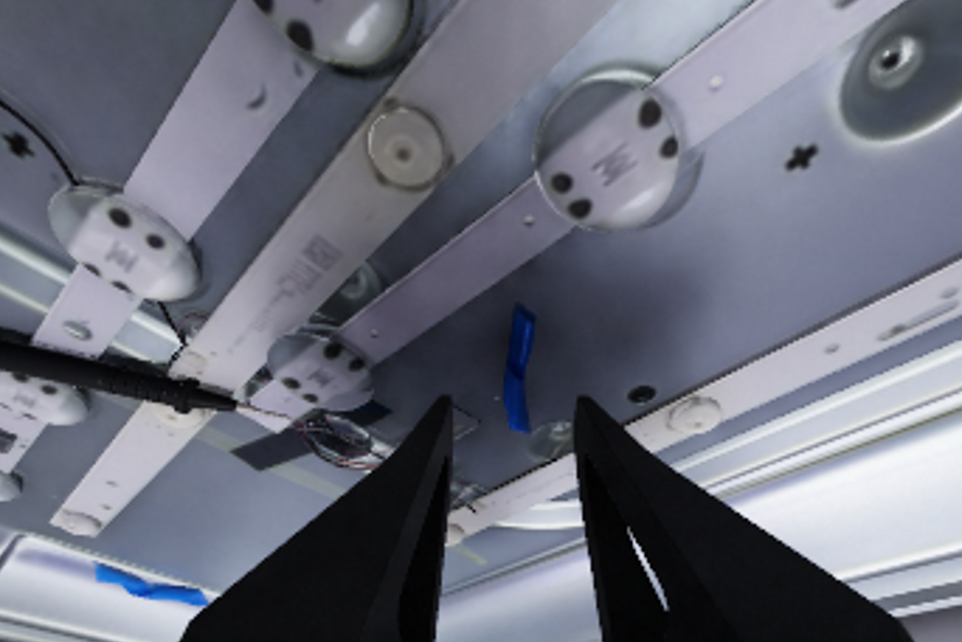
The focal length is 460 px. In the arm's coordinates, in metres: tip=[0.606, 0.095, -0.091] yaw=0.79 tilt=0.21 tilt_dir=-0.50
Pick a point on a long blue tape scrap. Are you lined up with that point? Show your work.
Long blue tape scrap: at (518, 356)
Where the gripper would land: (510, 386)
Offset right in the picture ≈ 0.002 m
Offset up in the picture ≈ 0.013 m
Picture right, in the arm's axes = (cos(yaw), sin(yaw)) = (cos(0.79), sin(0.79)) = (0.704, 0.710)
Picture up, in the arm's axes = (-sin(yaw), cos(yaw)) = (-0.710, 0.704)
Move = offset right × picture right + offset up × picture up = 0.002 × (0.704, 0.710) + 0.013 × (-0.710, 0.704) = (-0.008, 0.011) m
Target = tip + move = (0.606, 0.095) + (-0.008, 0.011) = (0.598, 0.106) m
Distance to move = √((-0.008)² + 0.011²) = 0.014 m
Lined up (within 0.02 m)? 0.014 < 0.02, so yes
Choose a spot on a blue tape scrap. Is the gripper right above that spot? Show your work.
Blue tape scrap: at (122, 578)
Where the gripper would land: (510, 386)
Offset right in the picture ≈ -0.186 m
Offset up in the picture ≈ -0.141 m
Picture right, in the arm's axes = (cos(yaw), sin(yaw)) = (cos(0.79), sin(0.79)) = (0.704, 0.710)
Picture up, in the arm's axes = (-sin(yaw), cos(yaw)) = (-0.710, 0.704)
Move = offset right × picture right + offset up × picture up = -0.186 × (0.704, 0.710) + (-0.141) × (-0.710, 0.704) = (-0.031, -0.231) m
Target = tip + move = (0.606, 0.095) + (-0.031, -0.231) = (0.575, -0.136) m
Distance to move = √((-0.031)² + (-0.231)²) = 0.233 m
Lined up (within 0.02 m)? 0.233 ≥ 0.02, so no
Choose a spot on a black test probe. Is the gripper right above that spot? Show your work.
Black test probe: at (37, 359)
Where the gripper would land: (510, 386)
Offset right in the picture ≈ -0.124 m
Offset up in the picture ≈ 0.012 m
Picture right, in the arm's axes = (cos(yaw), sin(yaw)) = (cos(0.79), sin(0.79)) = (0.704, 0.710)
Picture up, in the arm's axes = (-sin(yaw), cos(yaw)) = (-0.710, 0.704)
Move = offset right × picture right + offset up × picture up = -0.124 × (0.704, 0.710) + 0.012 × (-0.710, 0.704) = (-0.096, -0.080) m
Target = tip + move = (0.606, 0.095) + (-0.096, -0.080) = (0.510, 0.015) m
Distance to move = √((-0.096)² + (-0.080)²) = 0.125 m
Lined up (within 0.02 m)? 0.125 ≥ 0.02, so no
